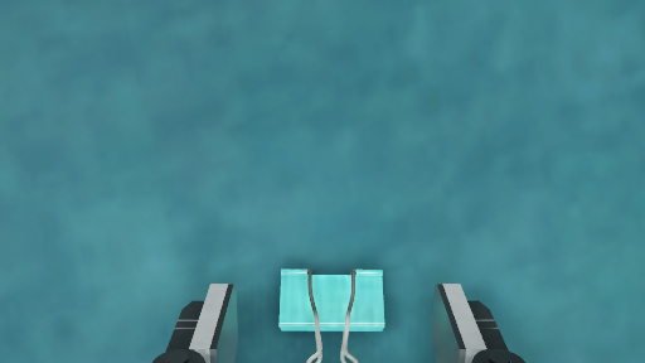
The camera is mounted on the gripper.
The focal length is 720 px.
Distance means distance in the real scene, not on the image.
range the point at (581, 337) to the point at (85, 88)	17 cm
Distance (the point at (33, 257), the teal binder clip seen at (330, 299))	9 cm
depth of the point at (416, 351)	23 cm
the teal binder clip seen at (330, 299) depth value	22 cm
